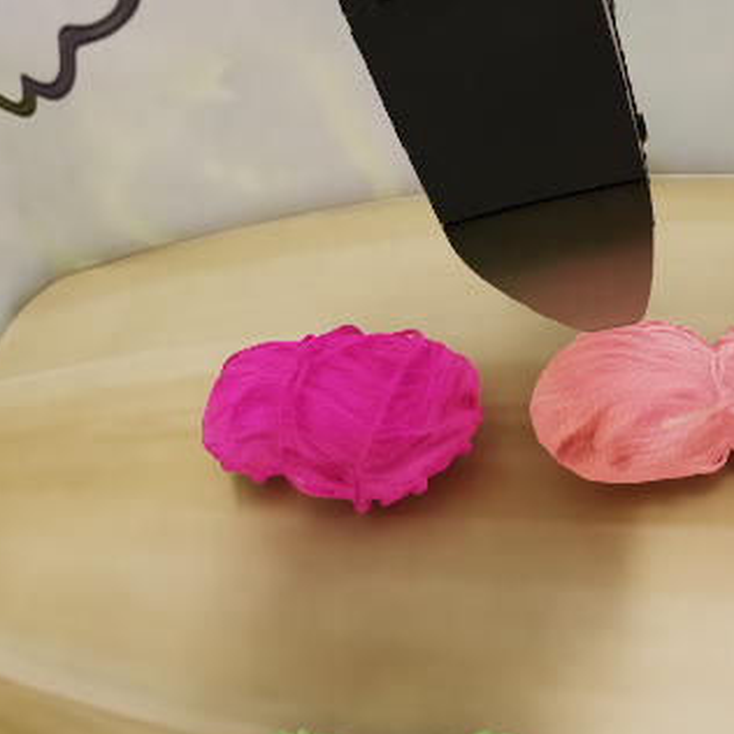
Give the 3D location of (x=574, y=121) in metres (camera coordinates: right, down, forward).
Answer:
(0.022, -0.029, 0.074)

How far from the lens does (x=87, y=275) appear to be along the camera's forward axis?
18.50 inches

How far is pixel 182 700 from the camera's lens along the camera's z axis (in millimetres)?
207

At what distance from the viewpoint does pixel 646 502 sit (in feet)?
0.614

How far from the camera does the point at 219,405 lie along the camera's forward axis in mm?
232

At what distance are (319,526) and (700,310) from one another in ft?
0.511

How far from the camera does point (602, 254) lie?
0.295ft

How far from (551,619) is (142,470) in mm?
192

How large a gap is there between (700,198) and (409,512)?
0.189 meters

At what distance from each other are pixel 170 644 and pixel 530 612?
128 mm

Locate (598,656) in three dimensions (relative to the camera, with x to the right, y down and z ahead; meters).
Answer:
(0.059, 0.075, 0.162)

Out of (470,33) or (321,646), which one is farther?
(321,646)

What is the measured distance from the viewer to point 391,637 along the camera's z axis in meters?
0.191

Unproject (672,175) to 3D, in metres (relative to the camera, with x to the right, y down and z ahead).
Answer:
(0.135, -0.096, 0.297)

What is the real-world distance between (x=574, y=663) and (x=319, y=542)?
0.315 ft

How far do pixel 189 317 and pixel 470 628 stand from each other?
24.0 cm

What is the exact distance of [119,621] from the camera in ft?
0.793

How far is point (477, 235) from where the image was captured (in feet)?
0.291

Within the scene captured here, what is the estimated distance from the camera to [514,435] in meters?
0.224
